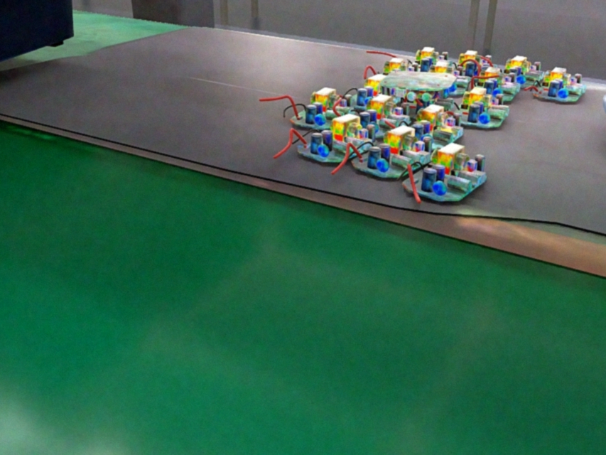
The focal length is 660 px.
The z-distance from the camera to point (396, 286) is 12.4 inches.
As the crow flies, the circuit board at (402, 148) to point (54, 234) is 9.0 inches.
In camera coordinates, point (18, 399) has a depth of 9.6 inches.
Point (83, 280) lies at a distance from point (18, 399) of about 3.2 inches.
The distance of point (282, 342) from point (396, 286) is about 2.7 inches.
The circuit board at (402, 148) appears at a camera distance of 17.6 inches.
